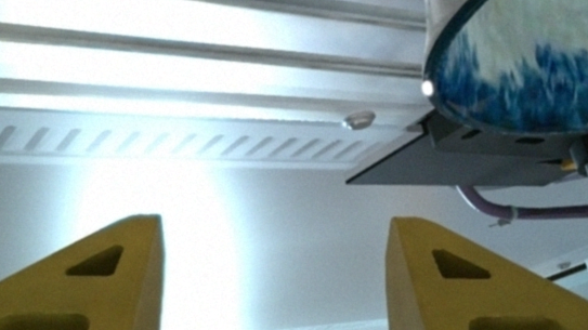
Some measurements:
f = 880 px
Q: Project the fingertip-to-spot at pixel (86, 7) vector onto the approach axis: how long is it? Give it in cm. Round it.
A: 10
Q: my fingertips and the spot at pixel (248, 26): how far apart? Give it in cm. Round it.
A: 13
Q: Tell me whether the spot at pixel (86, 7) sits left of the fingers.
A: yes
